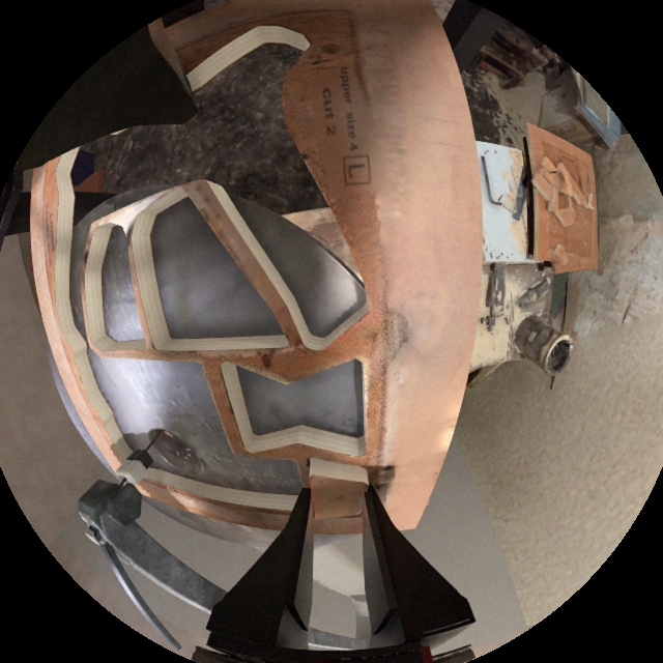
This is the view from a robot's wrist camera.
Q1. The wooden frame panel at pixel (364, 134) or the wooden board at pixel (554, 233), farther from camera?
A1. The wooden board.

Q2. Tell me how much more distant the point at (538, 347) is than the point at (399, 336). Use meters.
A2. About 0.360 m.

Q3. Would the point at (153, 350) be farther from the viewpoint than the point at (276, 519)? Write 1 for yes and 0 for no.
A3. 0

Q4. what is distance of the point at (207, 346) to the camera
Use meters.
A4. About 0.089 m.

